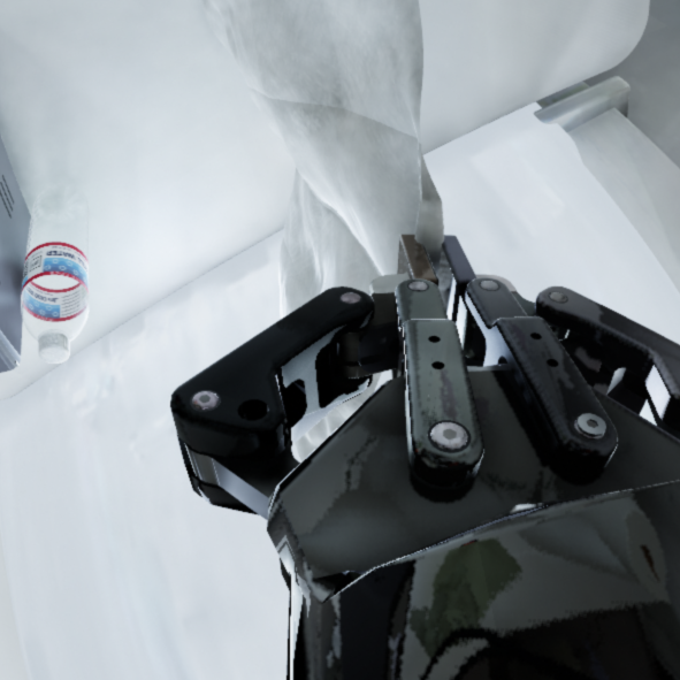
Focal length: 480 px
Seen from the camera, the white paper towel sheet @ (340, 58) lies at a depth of 17.9 cm.
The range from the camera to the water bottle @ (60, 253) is 36.6 cm.
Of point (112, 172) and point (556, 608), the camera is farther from point (112, 172).
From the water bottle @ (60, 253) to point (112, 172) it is 12.1 cm.
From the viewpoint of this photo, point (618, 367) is 10.5 cm away.
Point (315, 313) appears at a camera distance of 11.3 cm.
